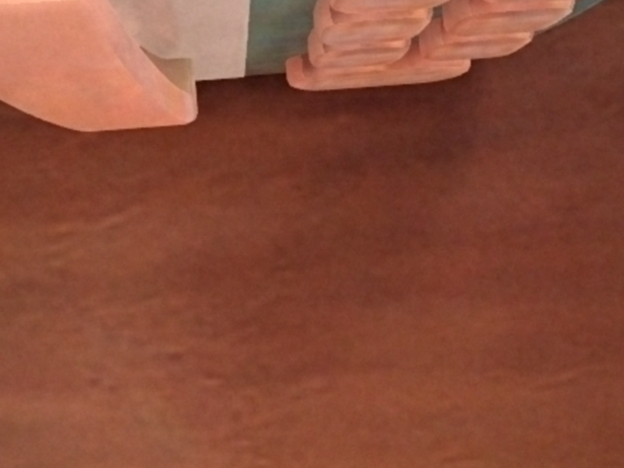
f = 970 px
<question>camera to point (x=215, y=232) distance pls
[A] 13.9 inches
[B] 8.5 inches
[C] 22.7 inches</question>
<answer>[B] 8.5 inches</answer>
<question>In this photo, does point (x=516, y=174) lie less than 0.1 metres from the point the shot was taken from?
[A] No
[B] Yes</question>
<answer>[A] No</answer>
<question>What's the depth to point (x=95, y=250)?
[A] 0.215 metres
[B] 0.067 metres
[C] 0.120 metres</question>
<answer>[A] 0.215 metres</answer>
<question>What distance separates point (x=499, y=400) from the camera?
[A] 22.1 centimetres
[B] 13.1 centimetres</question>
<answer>[A] 22.1 centimetres</answer>
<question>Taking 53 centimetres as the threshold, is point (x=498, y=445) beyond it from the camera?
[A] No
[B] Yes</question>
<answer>[A] No</answer>
